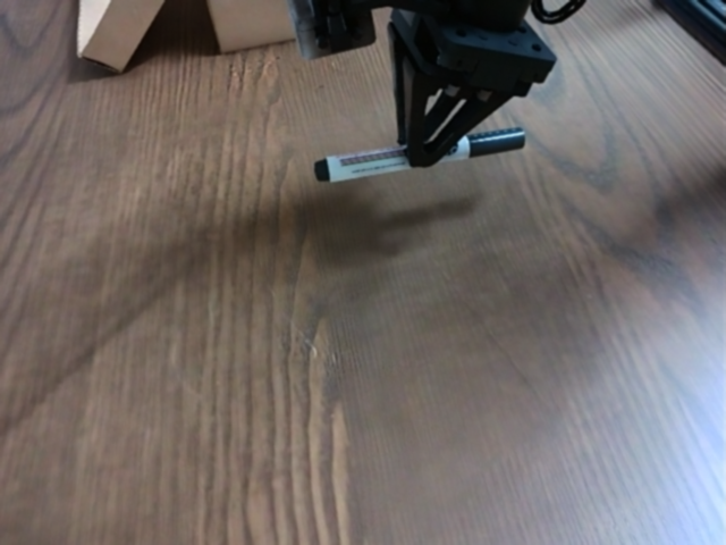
Q: What's the camera depth reading for the spot at pixel <90, 251>?
A: 444 mm.
Q: What is the distance between the camera and the spot at pixel <351, 479>?
A: 323 mm.
Q: Tell which is farther away: the spot at pixel <145, 316> or the spot at pixel <140, 1>.
A: The spot at pixel <140, 1>.
Q: Which is further into the scene, the spot at pixel <394, 446> or the spot at pixel <541, 117>?
A: The spot at pixel <541, 117>.
Q: Please tell me the depth of the spot at pixel <508, 185> as seen from the camera.
A: 462 mm.
Q: What is the direct line distance between the spot at pixel <145, 316> and the spot at pixel <90, 251>?
A: 80 mm.
